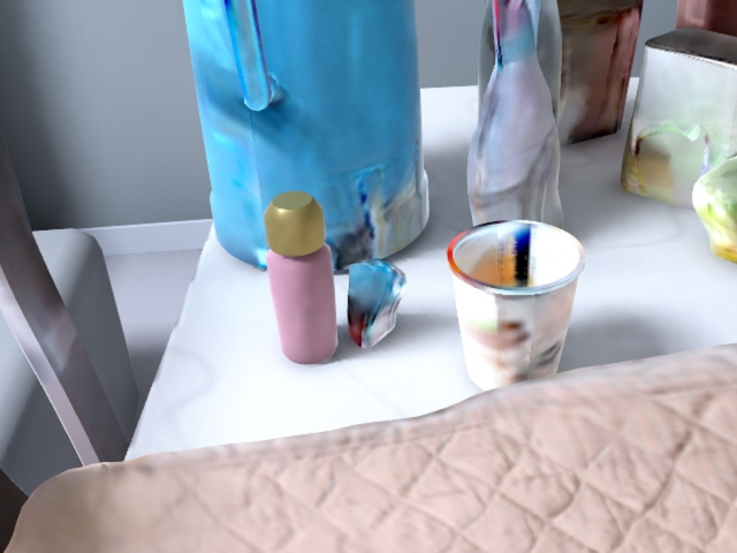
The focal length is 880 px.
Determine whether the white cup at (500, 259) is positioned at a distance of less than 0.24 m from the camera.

no

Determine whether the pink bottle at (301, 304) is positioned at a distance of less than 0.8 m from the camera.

yes

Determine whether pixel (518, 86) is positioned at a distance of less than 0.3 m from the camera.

no

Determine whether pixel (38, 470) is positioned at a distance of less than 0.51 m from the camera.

no

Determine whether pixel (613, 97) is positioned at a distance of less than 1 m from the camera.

yes

